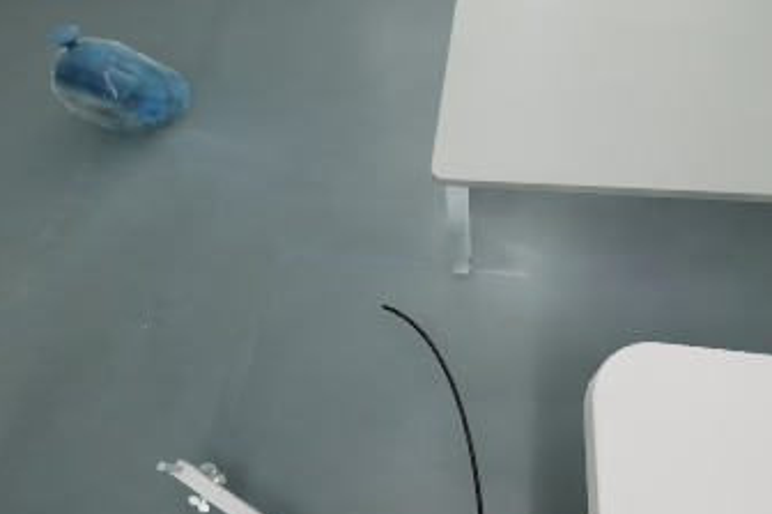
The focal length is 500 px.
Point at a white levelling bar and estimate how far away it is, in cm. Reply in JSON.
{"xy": [226, 501], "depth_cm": 82.9}
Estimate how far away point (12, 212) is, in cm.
138.5
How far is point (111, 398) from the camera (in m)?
1.07
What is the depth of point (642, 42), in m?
0.82
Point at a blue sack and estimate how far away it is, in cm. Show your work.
Pixel: (104, 99)
Edges: (95, 121), (128, 46)
Apparent size = sqrt((128 - 95)**2 + (121 - 46)**2) = 82 px
True size ~ 22.7 cm
Depth = focal length * true size / apparent size = 500 * 22.7 / 82 = 138.4 cm
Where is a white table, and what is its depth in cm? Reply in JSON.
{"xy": [736, 76], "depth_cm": 75.8}
